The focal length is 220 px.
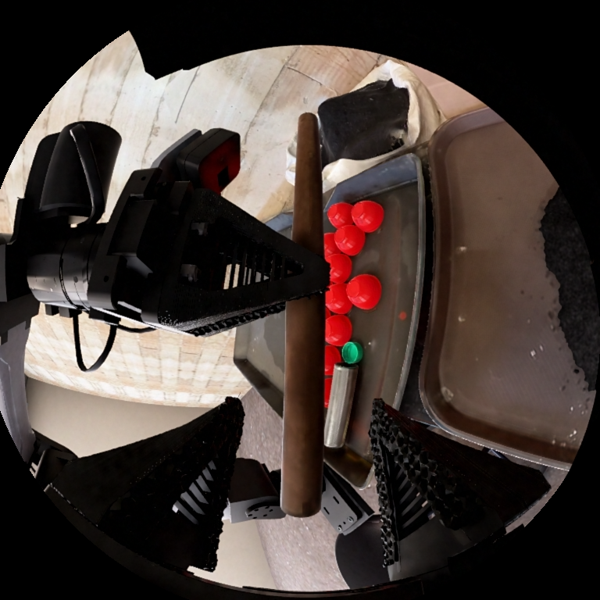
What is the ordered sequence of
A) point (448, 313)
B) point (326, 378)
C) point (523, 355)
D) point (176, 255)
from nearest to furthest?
1. point (176, 255)
2. point (523, 355)
3. point (448, 313)
4. point (326, 378)

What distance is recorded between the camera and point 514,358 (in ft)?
0.351

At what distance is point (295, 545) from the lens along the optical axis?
2.590 ft

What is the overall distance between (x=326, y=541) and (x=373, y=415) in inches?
51.67

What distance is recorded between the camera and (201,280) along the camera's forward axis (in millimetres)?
89

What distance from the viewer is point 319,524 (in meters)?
0.713

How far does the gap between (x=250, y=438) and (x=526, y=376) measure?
1959 millimetres

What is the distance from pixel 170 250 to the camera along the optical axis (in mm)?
79

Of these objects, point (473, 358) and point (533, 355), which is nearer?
point (533, 355)

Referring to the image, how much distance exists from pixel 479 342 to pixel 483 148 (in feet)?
0.620

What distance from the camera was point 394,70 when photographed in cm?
19.8

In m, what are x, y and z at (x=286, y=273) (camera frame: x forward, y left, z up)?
(0.132, 0.008, 0.016)

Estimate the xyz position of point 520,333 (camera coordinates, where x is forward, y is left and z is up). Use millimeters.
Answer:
(106, -168, -26)

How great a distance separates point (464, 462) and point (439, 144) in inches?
10.67

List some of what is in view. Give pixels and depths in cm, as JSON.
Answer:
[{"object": "brown wooden rod", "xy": [298, 414], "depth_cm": 9.6}, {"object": "metal tube", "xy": [343, 376], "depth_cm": 23.5}, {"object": "red container", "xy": [353, 237], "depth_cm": 26.2}]

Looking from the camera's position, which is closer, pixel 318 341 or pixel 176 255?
pixel 176 255

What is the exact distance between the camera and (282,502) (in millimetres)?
86

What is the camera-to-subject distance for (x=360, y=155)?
0.309 m
